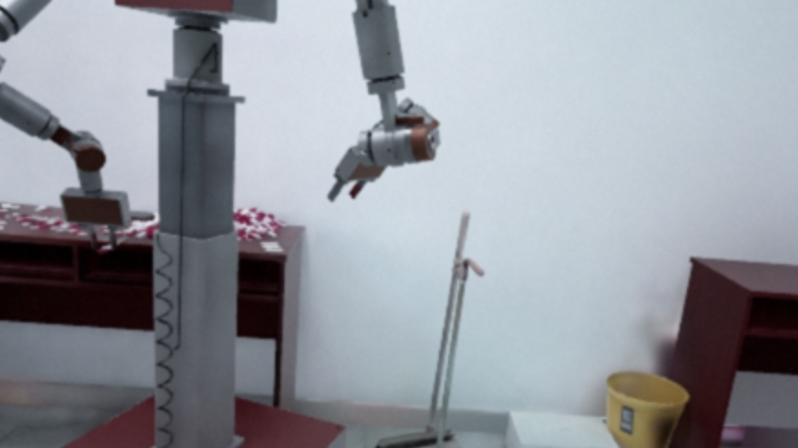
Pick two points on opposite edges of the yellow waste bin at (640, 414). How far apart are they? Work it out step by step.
Actual span ~ 22.8 cm
Edge pixels: (606, 425), (675, 425)
Span in the image = 675 - 606 = 69 px
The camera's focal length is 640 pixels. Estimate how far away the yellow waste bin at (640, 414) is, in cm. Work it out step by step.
Depth = focal length * actual span / span in the image = 640 * 22.8 / 69 = 211.5 cm
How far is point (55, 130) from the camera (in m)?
1.461
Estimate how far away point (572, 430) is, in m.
2.281
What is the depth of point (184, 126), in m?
1.364
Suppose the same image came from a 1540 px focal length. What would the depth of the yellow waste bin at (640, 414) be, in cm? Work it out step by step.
Depth = focal length * actual span / span in the image = 1540 * 22.8 / 69 = 508.9 cm
